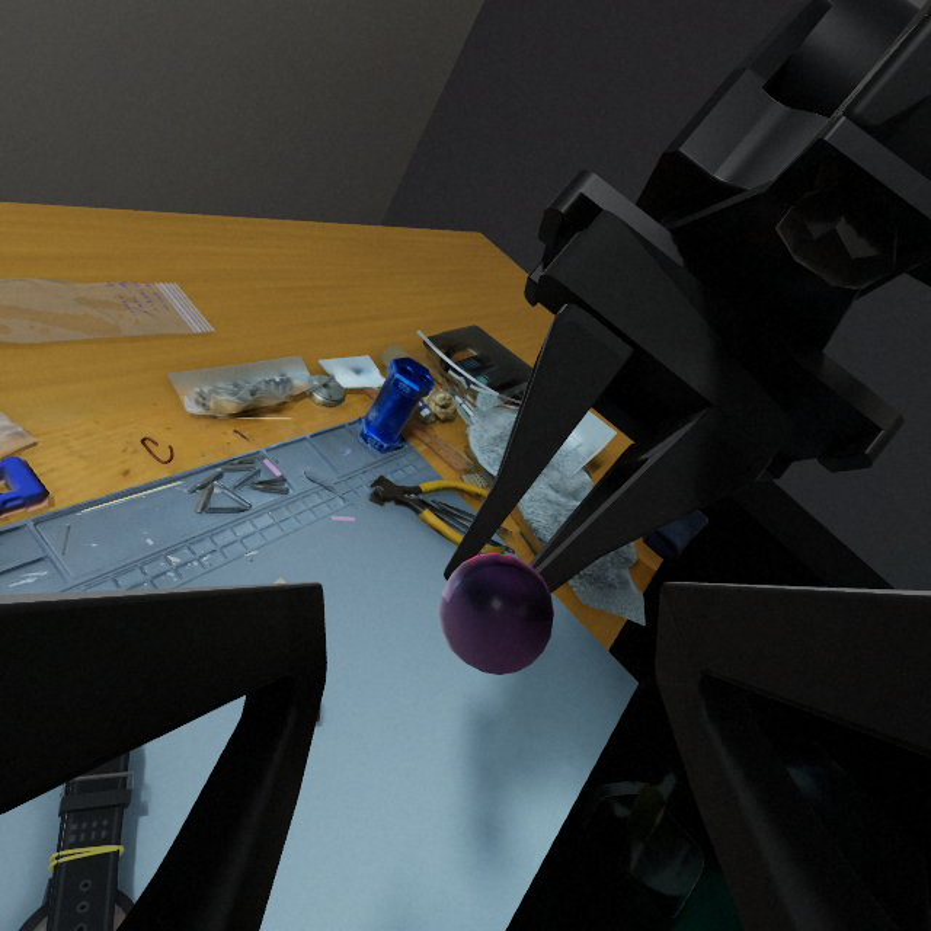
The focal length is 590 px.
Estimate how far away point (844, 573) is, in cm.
171.6
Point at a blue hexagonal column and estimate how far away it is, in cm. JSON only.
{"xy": [408, 387], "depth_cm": 47.4}
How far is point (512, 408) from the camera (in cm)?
67.0
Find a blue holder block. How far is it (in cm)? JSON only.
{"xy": [22, 493], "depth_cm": 32.1}
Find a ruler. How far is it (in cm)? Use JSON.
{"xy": [412, 425], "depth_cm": 57.2}
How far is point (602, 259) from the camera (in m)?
0.14
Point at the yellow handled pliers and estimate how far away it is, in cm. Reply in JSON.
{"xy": [397, 493], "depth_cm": 48.0}
